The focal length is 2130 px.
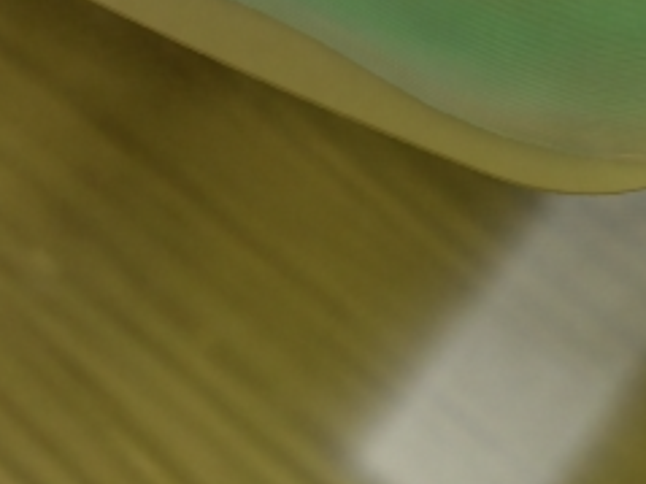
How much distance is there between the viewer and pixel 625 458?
0.310 metres

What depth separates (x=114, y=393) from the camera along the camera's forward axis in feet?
1.065

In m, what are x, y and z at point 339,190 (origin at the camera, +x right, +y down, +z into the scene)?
(0.003, -0.008, 0.324)

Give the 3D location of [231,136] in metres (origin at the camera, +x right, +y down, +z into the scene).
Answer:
(-0.014, -0.016, 0.328)

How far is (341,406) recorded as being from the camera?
1.044 feet

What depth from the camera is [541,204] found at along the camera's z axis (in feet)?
1.044

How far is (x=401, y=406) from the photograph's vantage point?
0.317 meters

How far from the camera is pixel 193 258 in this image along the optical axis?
32.6 cm

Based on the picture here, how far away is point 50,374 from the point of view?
1.072 ft

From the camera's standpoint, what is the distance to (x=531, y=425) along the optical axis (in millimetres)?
313

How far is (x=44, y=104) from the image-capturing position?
33.4 centimetres

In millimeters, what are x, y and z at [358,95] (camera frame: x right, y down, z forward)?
(5, -20, 290)
